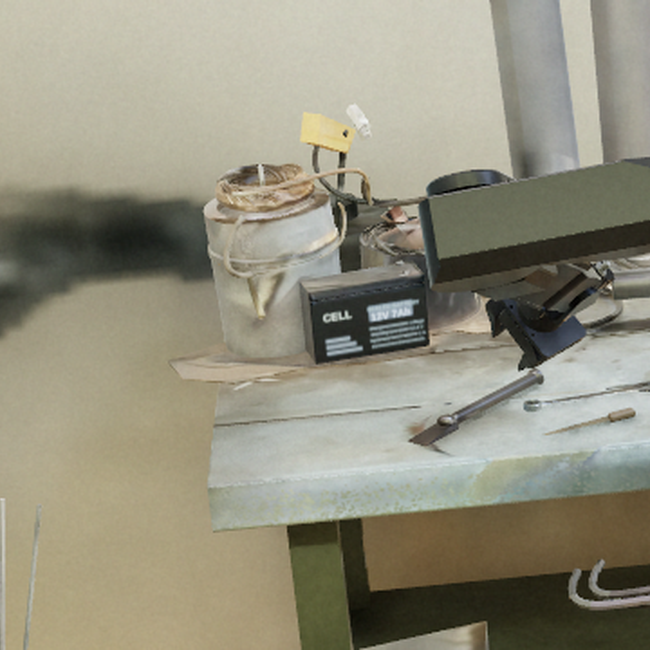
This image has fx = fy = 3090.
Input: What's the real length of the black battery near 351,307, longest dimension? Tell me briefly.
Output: Lengthwise, the black battery near 351,307 comes in at around 0.5ft.
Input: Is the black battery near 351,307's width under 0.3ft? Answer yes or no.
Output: no
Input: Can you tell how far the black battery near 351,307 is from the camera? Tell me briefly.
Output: In camera coordinates, the black battery near 351,307 has a depth of 12.7ft.
